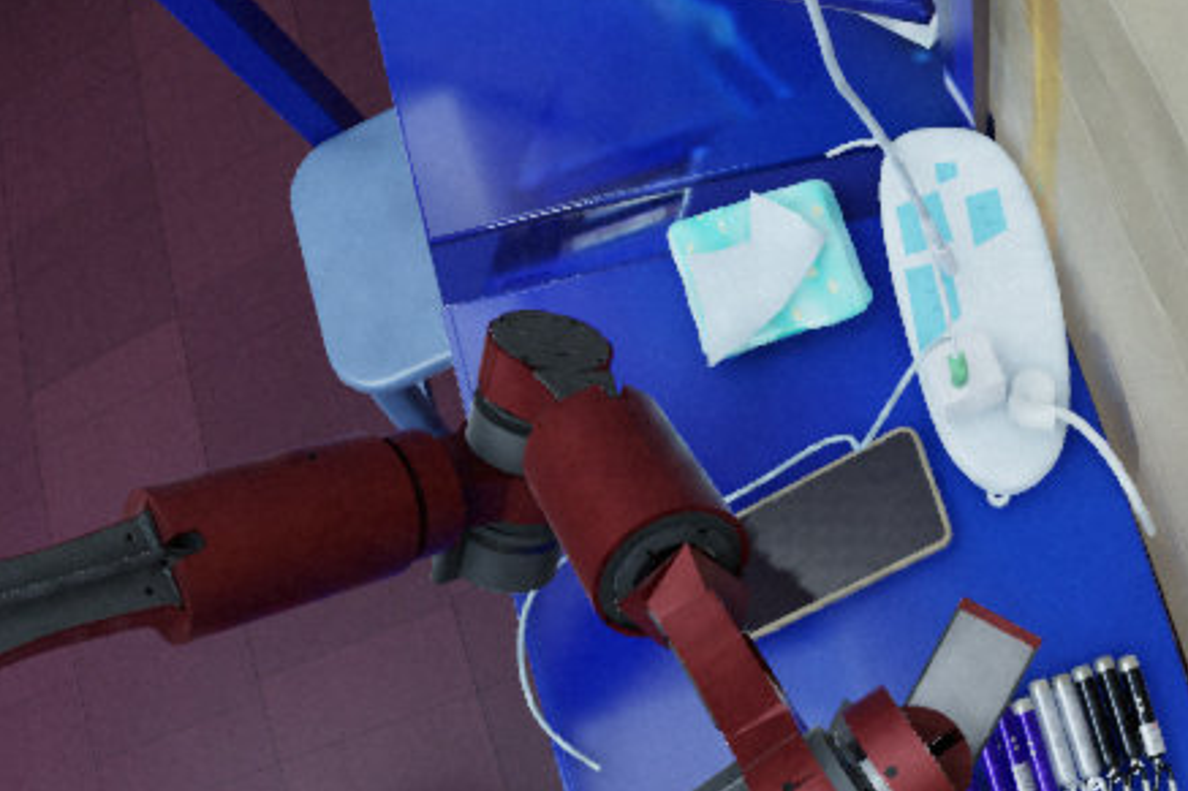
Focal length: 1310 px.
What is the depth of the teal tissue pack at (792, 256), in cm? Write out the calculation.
Real size ≈ 11.1 cm
Opposite edges: (687, 293), (850, 237)
Size in pixels = √((850 − 687)² + (293 − 237)²) = 172 px
Distance from the camera = focal length × real size ÷ size in pixels = 1310 × 11.1 ÷ 172 = 84.5 cm
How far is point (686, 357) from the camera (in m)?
0.859
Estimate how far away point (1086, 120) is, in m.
0.606
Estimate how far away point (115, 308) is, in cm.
188.6
